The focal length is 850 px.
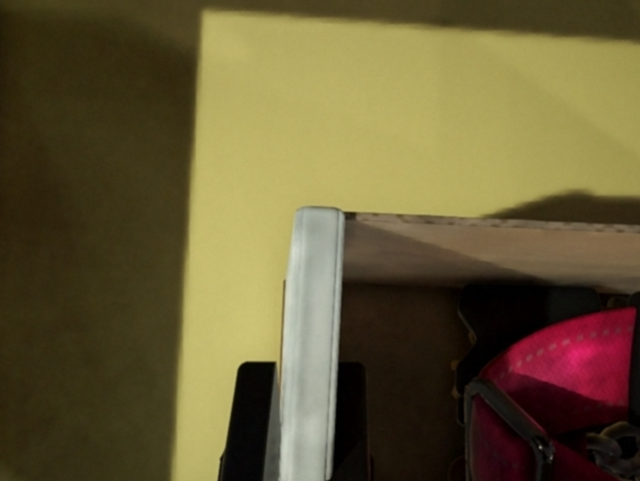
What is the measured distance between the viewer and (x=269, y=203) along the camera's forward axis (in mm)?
209

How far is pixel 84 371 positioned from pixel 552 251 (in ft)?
0.37

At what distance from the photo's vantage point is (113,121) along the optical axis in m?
0.21

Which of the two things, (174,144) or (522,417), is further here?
(174,144)

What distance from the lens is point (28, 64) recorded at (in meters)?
0.21

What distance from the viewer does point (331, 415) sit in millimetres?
121

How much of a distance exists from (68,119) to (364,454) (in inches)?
4.89

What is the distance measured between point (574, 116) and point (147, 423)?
13.1cm

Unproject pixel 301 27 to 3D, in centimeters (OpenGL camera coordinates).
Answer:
(-0.5, 5.4, -21.6)

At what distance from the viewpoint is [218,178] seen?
20.9cm

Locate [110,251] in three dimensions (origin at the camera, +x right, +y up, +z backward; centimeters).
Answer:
(-5.0, -0.3, -20.5)

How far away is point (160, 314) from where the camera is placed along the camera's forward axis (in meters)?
0.20

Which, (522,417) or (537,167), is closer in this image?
(522,417)

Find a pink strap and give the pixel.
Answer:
[552, 374]

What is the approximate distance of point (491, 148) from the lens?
0.21 m

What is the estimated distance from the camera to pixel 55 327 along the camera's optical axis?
20.1 cm

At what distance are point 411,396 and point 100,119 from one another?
0.331 feet

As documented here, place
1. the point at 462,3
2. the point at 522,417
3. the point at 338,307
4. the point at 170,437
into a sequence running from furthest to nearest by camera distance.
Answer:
1. the point at 462,3
2. the point at 170,437
3. the point at 522,417
4. the point at 338,307
